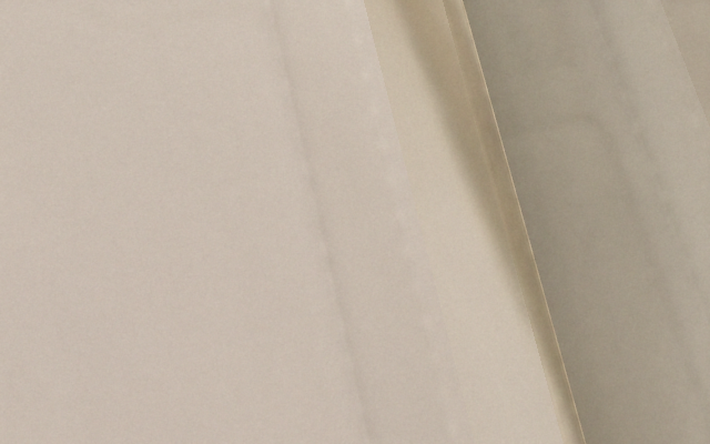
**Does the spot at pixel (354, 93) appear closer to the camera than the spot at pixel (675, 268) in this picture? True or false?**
true

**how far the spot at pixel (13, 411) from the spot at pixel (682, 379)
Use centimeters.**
22.6 centimetres

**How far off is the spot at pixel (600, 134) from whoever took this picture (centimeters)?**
59.6 centimetres

